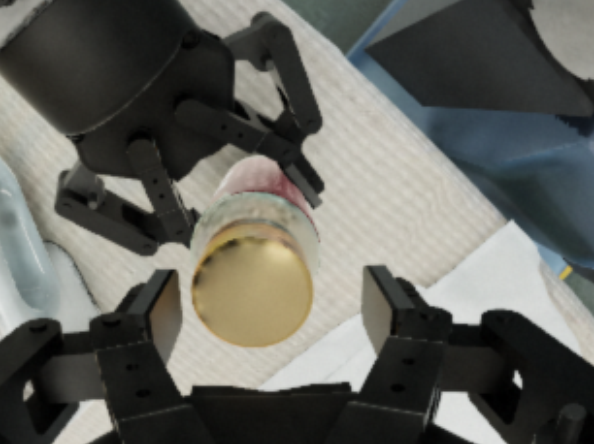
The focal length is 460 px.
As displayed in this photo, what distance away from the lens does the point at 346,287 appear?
33.2 cm

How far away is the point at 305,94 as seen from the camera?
0.201 metres

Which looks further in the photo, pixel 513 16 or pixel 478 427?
pixel 478 427

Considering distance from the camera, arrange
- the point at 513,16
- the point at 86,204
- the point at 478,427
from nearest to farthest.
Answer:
the point at 86,204
the point at 513,16
the point at 478,427

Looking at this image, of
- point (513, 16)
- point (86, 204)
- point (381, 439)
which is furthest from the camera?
point (513, 16)

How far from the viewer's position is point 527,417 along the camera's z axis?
0.084 metres

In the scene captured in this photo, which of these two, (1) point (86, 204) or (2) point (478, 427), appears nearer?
(1) point (86, 204)

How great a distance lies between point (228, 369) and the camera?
344mm

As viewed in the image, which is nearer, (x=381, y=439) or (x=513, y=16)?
(x=381, y=439)

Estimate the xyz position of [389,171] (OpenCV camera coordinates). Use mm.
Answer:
(64, -35, 312)

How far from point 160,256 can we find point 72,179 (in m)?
0.131

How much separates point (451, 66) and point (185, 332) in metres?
0.392

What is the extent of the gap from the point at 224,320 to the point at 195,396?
6.6 centimetres

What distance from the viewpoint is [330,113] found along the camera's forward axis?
0.979 ft

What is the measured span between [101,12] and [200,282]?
0.309 ft

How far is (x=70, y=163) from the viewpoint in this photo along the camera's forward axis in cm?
29.5

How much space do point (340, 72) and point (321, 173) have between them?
0.229 feet

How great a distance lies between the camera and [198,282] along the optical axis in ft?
0.470

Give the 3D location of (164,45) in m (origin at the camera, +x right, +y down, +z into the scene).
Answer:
(-0.048, -0.062, 0.149)

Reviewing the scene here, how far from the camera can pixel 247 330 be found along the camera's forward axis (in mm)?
149

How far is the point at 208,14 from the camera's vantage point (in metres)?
0.276

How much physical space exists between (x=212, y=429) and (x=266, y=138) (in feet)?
0.512

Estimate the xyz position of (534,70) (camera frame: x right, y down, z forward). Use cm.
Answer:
(20.0, -12.1, 32.9)
